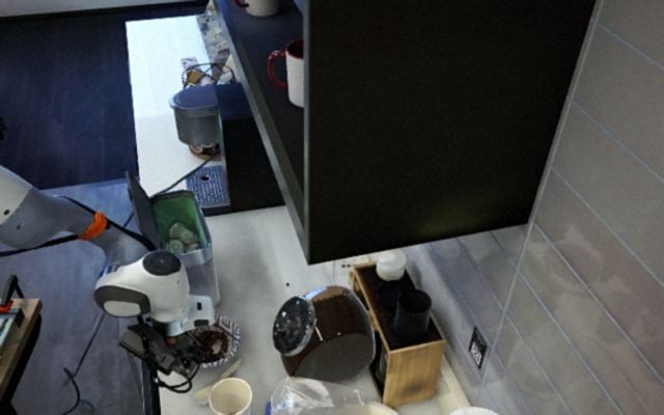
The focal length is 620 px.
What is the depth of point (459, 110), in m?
0.754
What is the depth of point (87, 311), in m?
2.651
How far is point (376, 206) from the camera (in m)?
0.818
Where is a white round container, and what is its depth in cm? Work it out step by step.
Position in the image: (393, 267)
Edge pixels: (376, 265), (405, 265)
Size in the image = 405 - 376 = 29 px
True size: about 6.4 cm
Distance = focal length * true size / size in the image = 620 * 6.4 / 29 = 136.8 cm
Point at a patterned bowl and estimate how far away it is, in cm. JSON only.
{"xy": [234, 337], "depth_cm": 147.0}
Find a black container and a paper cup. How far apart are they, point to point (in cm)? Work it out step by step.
Black container: at (405, 323), depth: about 124.2 cm
Paper cup: at (223, 394), depth: about 129.8 cm
Offset in the image plane: about 40.9 cm
Depth offset = 129.8 - 124.2 = 5.6 cm
Distance = sqrt(offset in the image plane^2 + depth offset^2) = sqrt(40.9^2 + 5.6^2) = 41.3 cm
